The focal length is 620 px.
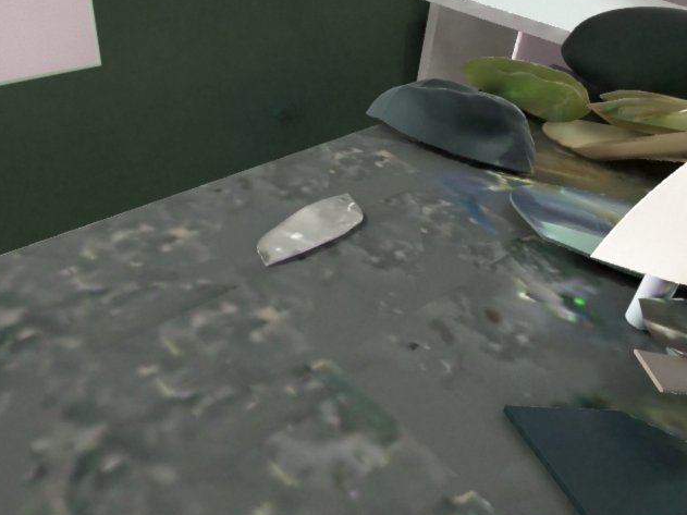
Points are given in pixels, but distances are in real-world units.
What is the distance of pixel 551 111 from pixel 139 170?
16.97 inches

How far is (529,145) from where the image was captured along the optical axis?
0.479 metres

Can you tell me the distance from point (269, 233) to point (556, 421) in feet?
0.636

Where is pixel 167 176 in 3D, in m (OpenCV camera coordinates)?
(-0.205, -0.094, 0.711)

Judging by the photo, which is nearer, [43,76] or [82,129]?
[43,76]

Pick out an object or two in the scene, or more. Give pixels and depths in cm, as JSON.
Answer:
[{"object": "dark offcut", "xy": [617, 456], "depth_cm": 27.1}, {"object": "dark curved sheet", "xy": [493, 125], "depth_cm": 48.0}]

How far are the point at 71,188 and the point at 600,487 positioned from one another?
565 millimetres

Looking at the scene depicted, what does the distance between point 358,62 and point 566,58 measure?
0.293 meters

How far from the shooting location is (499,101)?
0.514 meters

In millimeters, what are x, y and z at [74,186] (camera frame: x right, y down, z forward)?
(-281, -74, 635)

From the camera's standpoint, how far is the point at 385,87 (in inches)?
35.41

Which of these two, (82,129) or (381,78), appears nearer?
(82,129)

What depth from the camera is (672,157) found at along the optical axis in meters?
0.459

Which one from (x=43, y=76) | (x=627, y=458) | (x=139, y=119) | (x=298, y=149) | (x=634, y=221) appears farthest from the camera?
(x=298, y=149)

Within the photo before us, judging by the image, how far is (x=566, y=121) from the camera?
0.540 meters

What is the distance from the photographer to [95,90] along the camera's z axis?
0.597m

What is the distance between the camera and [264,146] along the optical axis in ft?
2.599

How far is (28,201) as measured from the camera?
23.95 inches
